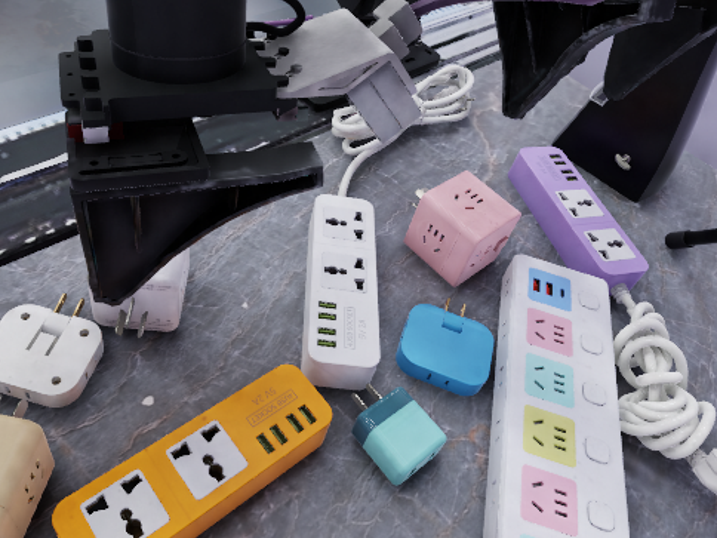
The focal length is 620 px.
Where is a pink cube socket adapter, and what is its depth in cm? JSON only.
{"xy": [451, 246], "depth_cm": 48.3}
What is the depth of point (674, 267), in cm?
56.7
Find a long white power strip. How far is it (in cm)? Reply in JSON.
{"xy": [559, 310], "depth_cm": 46.6}
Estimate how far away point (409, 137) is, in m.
0.63
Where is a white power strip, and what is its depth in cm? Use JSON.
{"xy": [339, 249], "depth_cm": 46.9}
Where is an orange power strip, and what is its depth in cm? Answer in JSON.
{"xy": [104, 523], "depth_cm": 31.5}
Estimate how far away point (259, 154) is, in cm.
25.9
